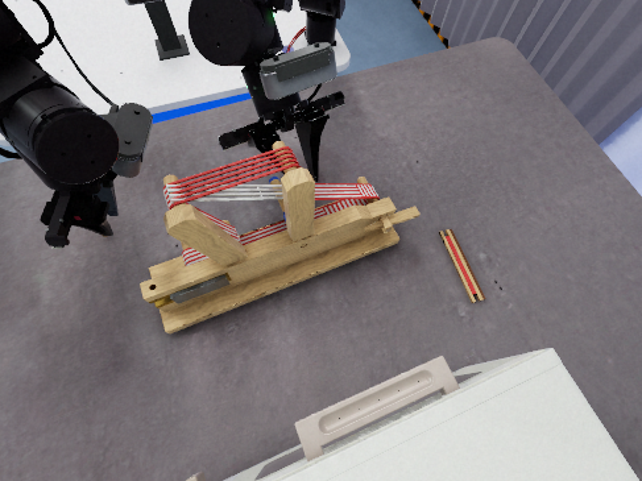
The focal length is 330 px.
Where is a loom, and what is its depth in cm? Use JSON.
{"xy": [280, 272], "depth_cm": 48.1}
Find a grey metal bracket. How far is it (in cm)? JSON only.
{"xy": [187, 291], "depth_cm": 41.2}
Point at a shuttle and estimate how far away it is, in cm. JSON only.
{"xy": [468, 281], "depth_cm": 49.6}
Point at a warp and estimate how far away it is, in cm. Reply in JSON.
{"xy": [197, 197], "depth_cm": 32.1}
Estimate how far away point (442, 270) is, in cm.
50.9
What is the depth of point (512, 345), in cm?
46.9
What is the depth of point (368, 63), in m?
1.795
